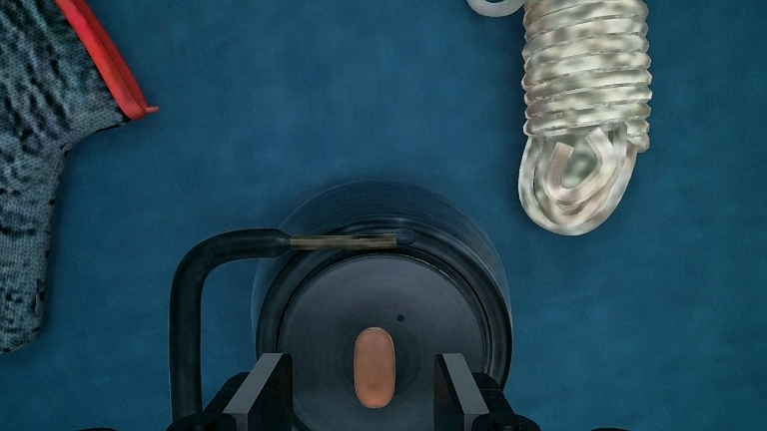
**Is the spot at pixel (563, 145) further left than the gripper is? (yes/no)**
no

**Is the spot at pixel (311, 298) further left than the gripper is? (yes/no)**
yes

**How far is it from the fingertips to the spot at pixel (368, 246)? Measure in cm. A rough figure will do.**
4 centimetres

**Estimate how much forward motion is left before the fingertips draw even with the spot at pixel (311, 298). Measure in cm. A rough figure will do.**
2 centimetres

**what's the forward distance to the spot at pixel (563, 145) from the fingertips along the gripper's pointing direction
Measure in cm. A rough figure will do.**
5 centimetres

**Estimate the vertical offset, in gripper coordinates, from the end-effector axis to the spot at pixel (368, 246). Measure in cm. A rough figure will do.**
4 centimetres up

